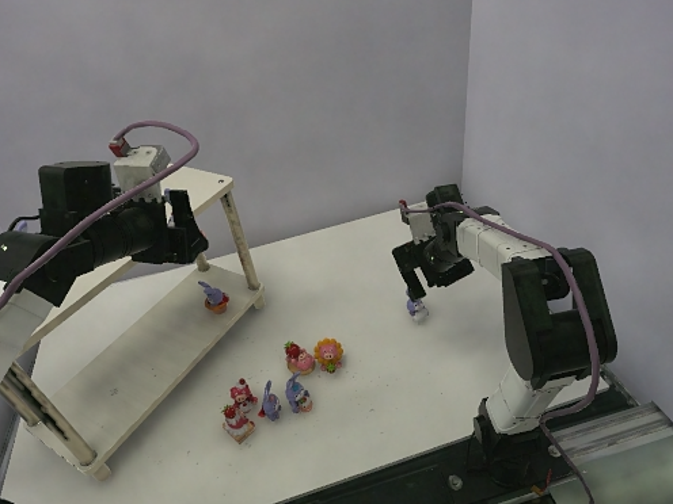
1. Is the separation between the purple rabbit toy at (273, 400) and the camera under 600 mm?
No
2. Is the separation between the pink animal toy at (333, 357) and the camera under 470 mm?
No
3. Is the separation between point (288, 483) and the camera under 2000 mm?
Yes
4. Is the separation between point (29, 41) and the camera under 2000 mm?
Yes
